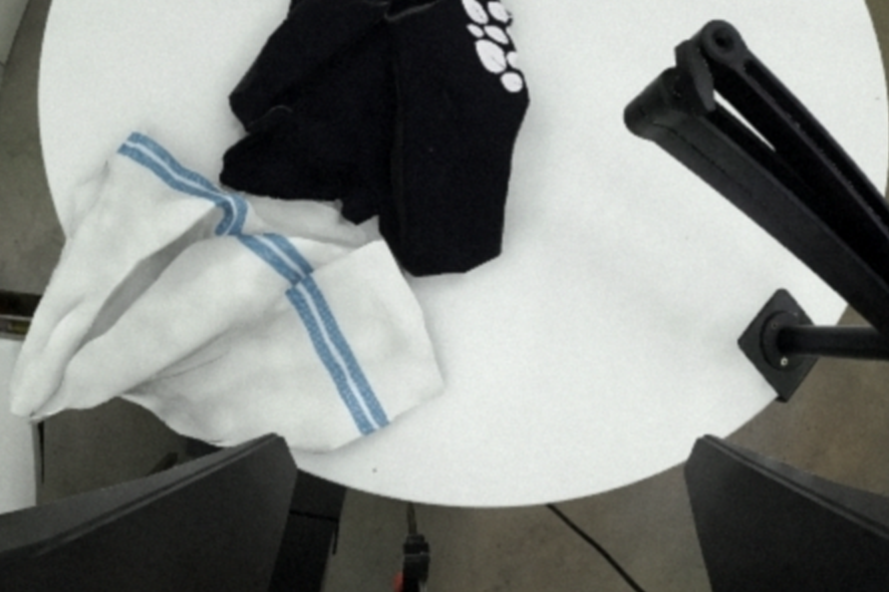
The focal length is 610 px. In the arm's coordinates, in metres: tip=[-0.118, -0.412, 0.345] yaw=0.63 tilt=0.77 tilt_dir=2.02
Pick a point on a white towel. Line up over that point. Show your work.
White towel: at (325, 367)
Where the gripper would land: (414, 355)
Offset right in the image ≈ -0.068 m
Offset up in the image ≈ -0.010 m
Image right, in the arm's axes = (cos(yaw), sin(yaw)) = (cos(0.63), sin(0.63)) = (0.808, 0.589)
Image up, in the arm's axes = (-sin(yaw), cos(yaw)) = (-0.589, 0.808)
Move = offset right × image right + offset up × image up = -0.068 × (0.808, 0.589) + (-0.010) × (-0.589, 0.808) = (-0.049, -0.048) m
Goal = tip + move = (-0.118, -0.412) + (-0.049, -0.048) = (-0.167, -0.460) m
Length of the move = √((-0.049)² + (-0.048)²) = 0.069 m
Lined up before moving (within 0.02 m)? 0.069 ≥ 0.02, so no
